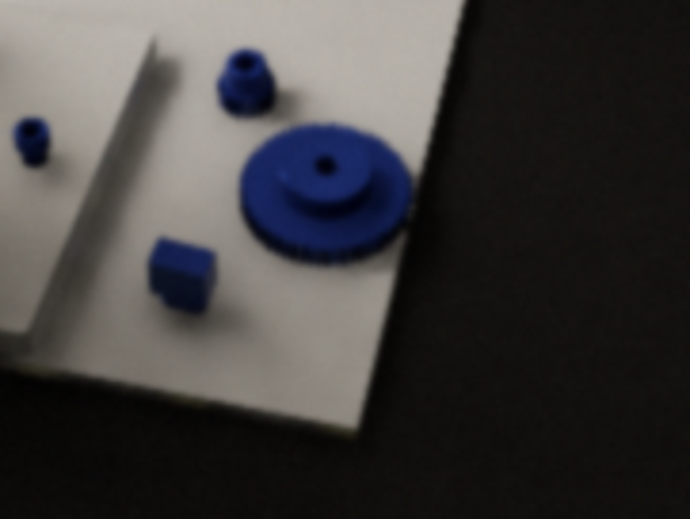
- Tell me the distance from the viewpoint to the spot at (108, 74). Answer in cm. No need to be exact. Use a full sentence.
- The spot at (108, 74) lies at roughly 61 cm from the camera.
- What is the Euclidean distance between the spot at (543, 47) and the blue toothed disc at (299, 200) (cm)? No need to be exact. Use a full sentence.
- A straight line from the spot at (543, 47) to the blue toothed disc at (299, 200) would be 15 cm long.
- nearer the camera? the spot at (177, 307) or the spot at (463, 78)
Use a full sentence.
- Of the spot at (177, 307) and the spot at (463, 78), the lower depth value goes to the spot at (177, 307).
- The spot at (543, 47) and the spot at (512, 410): which of them is farther from the lens? Use a full sentence.
- Checking the spot at (543, 47) against the spot at (512, 410), the farther from the camera turns out to be the spot at (543, 47).
- Need depth of the blue toothed disc at (299, 200) from the camera. Answer in cm. No need to be exact. Use a full sentence.
- In this image, the depth of the blue toothed disc at (299, 200) is roughly 57 cm.
- Can you tell if the blue toothed cylinder at (253, 74) is more than 40 cm away from the camera?
- yes
- Give the depth of the spot at (371, 234) relative to the camera. Answer in cm. No need to be exact. Use a full sentence.
- The spot at (371, 234) appears at a camera distance of 57 cm.
